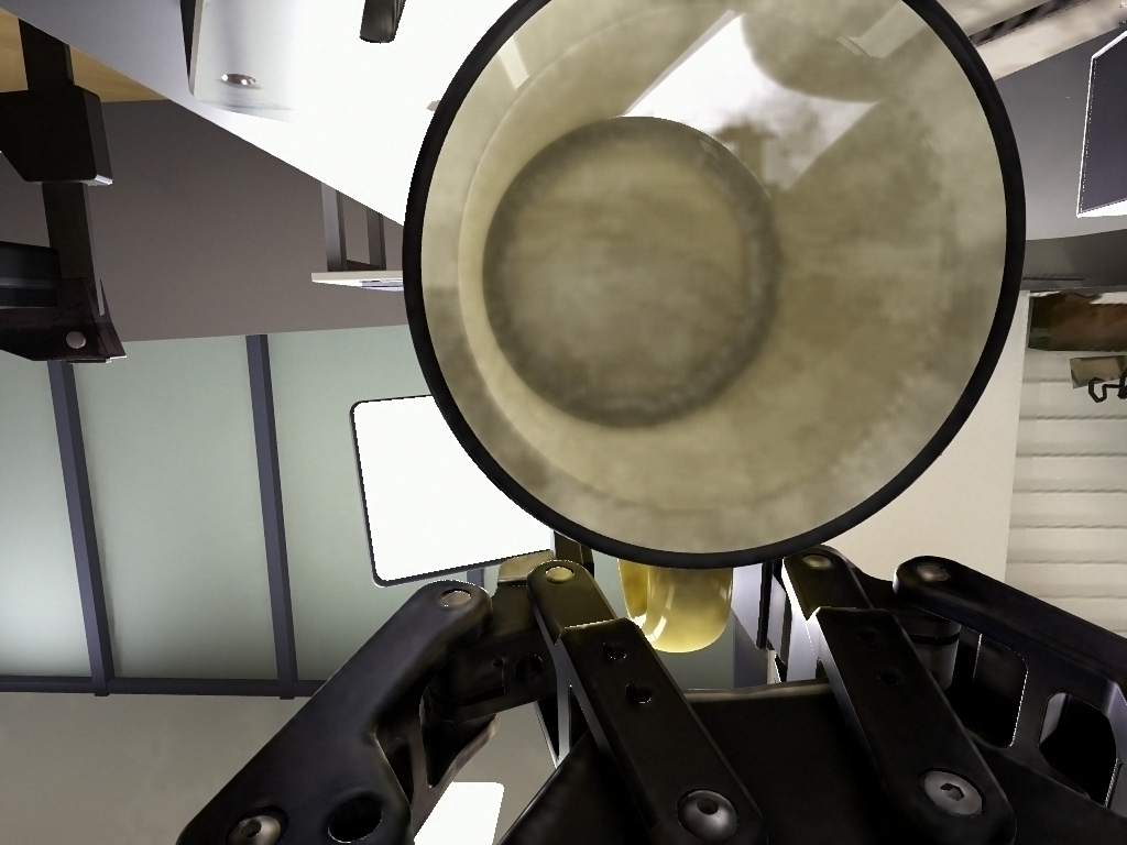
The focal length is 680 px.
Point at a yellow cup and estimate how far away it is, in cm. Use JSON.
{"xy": [678, 191], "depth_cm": 17.6}
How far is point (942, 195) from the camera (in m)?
0.112
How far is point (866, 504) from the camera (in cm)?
11.3
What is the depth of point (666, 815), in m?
0.068
